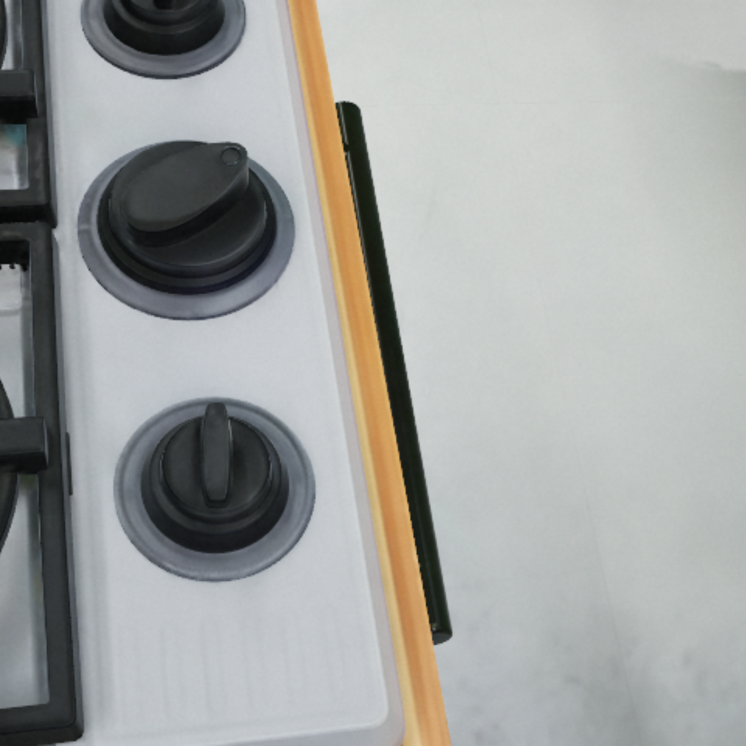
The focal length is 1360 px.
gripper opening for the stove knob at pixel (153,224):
0.049 meters
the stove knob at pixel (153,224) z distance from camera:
0.357 meters
